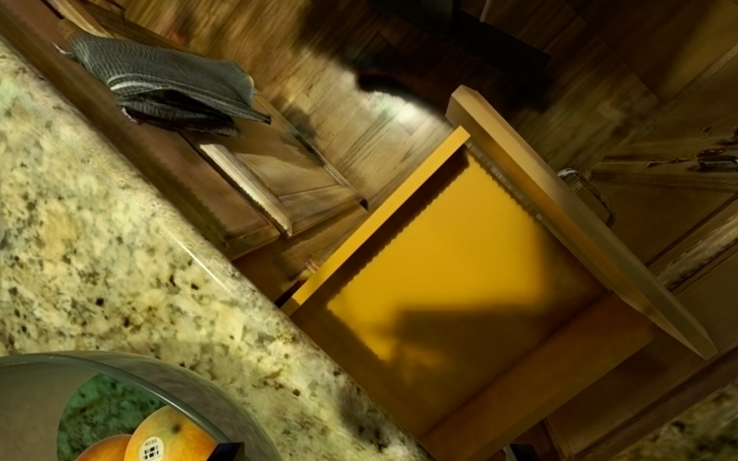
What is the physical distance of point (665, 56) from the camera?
0.990m

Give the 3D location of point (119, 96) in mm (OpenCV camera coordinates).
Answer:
(-266, -143, 403)

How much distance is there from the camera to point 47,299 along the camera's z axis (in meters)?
0.326

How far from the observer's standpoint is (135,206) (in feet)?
0.972

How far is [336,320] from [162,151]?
0.278 meters

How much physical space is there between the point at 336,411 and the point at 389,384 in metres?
0.186

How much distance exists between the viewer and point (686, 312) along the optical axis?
0.309 metres

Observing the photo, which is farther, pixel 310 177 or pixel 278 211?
pixel 310 177

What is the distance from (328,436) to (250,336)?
10.6 centimetres

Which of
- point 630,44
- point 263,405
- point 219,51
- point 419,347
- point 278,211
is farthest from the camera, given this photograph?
point 219,51

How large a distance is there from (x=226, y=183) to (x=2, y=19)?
0.255m

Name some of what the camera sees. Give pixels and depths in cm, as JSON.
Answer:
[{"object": "hanging dish towel", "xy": [144, 84], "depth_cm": 40.7}, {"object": "wooden drawer", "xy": [473, 348], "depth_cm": 44.3}]

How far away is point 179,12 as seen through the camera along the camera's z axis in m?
1.186

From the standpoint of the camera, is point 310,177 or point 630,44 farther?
point 630,44

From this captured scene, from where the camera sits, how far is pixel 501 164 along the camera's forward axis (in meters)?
0.373

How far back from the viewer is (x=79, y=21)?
1.725 ft

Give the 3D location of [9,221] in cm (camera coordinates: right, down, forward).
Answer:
(-30.2, -0.7, 31.8)

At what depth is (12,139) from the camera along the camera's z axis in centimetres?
30.3
